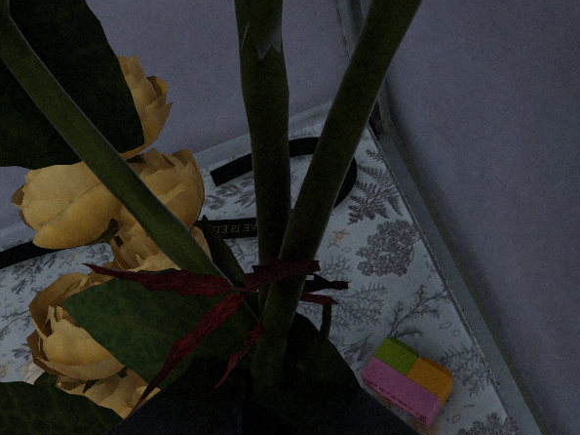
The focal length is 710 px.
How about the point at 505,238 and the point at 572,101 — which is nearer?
the point at 572,101

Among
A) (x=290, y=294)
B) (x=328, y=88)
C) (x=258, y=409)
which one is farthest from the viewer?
(x=328, y=88)

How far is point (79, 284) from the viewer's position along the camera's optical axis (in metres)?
0.268

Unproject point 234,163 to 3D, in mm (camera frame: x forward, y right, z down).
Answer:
(767, -60, -59)

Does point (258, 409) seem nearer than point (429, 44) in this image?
Yes

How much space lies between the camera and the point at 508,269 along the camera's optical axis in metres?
0.548

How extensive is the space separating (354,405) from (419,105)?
57.5 cm

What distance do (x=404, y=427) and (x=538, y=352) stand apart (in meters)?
0.503

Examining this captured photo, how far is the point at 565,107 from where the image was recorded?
32.4 cm

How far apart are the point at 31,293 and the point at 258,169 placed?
73.2cm

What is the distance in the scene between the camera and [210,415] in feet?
0.292

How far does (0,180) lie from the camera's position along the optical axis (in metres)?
0.750

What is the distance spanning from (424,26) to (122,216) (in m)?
0.333

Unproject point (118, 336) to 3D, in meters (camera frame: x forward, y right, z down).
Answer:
(0.117, -0.028, 0.020)

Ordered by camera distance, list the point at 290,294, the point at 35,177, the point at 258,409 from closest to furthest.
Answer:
the point at 290,294 → the point at 258,409 → the point at 35,177

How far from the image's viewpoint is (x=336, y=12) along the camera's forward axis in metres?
0.679

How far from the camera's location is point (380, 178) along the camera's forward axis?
0.721 meters

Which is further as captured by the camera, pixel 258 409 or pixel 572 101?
pixel 572 101

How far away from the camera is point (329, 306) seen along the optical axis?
98mm

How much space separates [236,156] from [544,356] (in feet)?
1.269

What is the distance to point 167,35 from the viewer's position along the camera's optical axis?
26.03 inches

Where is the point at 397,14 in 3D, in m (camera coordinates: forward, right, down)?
(0.060, 0.009, -0.017)

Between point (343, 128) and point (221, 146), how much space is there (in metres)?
0.745
